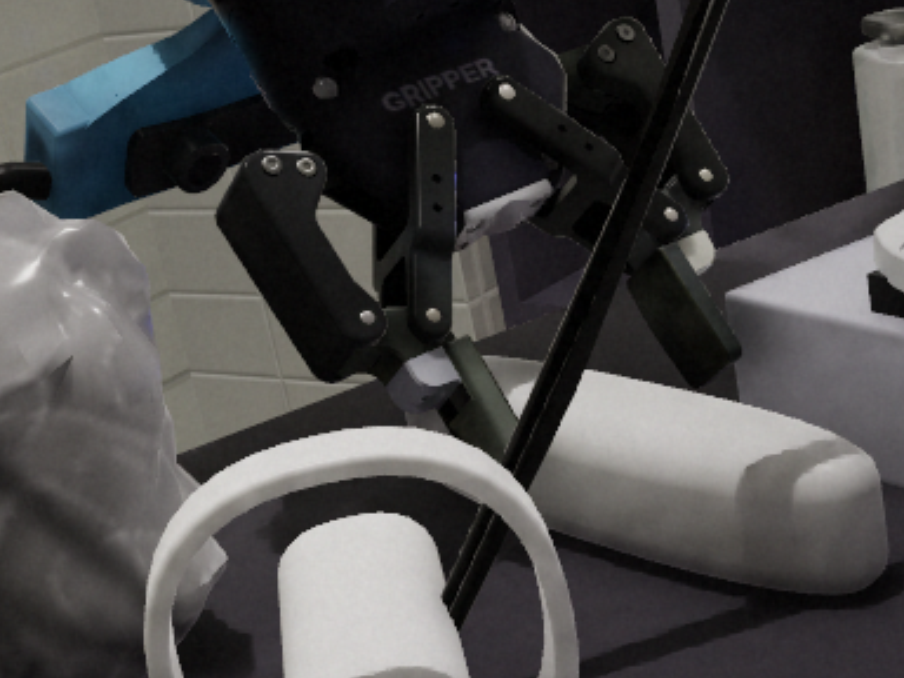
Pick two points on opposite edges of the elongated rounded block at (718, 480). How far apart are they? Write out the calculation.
Real size ≈ 4.6 cm
Edge pixels: (696, 571), (738, 402)
Size in the image = √((738 - 696)² + (571 - 402)²) = 174 px
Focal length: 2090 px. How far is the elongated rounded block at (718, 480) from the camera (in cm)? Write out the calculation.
Depth = focal length × real size / size in the image = 2090 × 4.6 / 174 = 55.3 cm
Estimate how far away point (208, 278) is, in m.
1.787
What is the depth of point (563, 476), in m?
0.559
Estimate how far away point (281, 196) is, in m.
0.545
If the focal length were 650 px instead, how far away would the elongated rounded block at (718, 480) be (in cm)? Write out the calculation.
Depth = focal length × real size / size in the image = 650 × 4.6 / 174 = 17.2 cm
